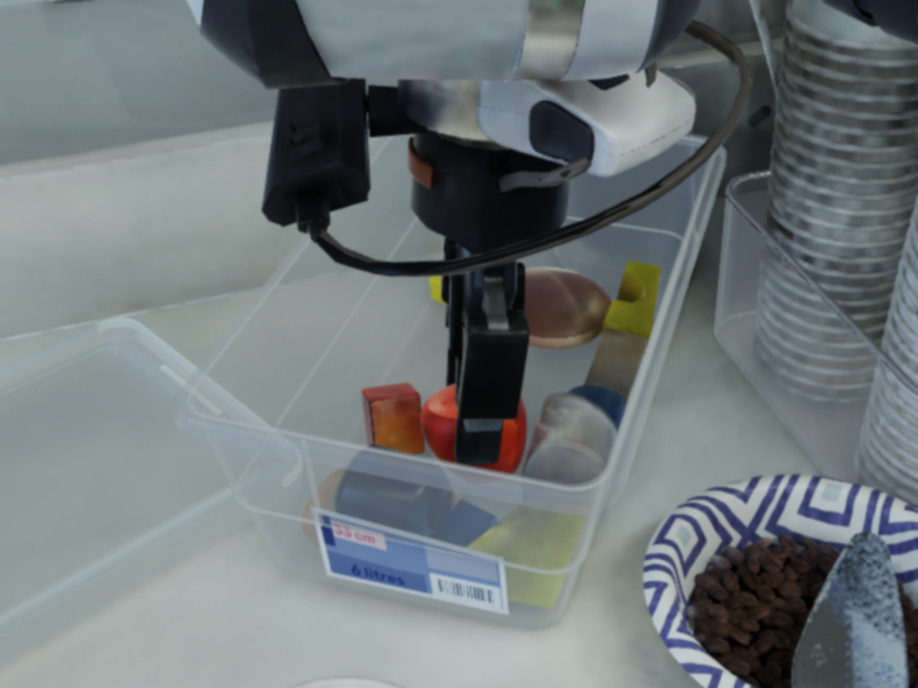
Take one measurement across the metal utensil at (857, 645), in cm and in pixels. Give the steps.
Actual size ≈ 4.5 cm
Opposite edges: (797, 645), (906, 645)
Size in the image = 906 - 797 = 109 px
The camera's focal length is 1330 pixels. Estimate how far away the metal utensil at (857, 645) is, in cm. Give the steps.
Depth = focal length × actual size / size in the image = 1330 × 4.5 / 109 = 54.9 cm
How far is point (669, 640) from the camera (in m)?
0.573
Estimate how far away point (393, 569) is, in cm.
61.6
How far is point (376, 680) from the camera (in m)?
0.453
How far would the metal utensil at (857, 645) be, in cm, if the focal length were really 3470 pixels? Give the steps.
Depth = focal length × actual size / size in the image = 3470 × 4.5 / 109 = 143.3 cm
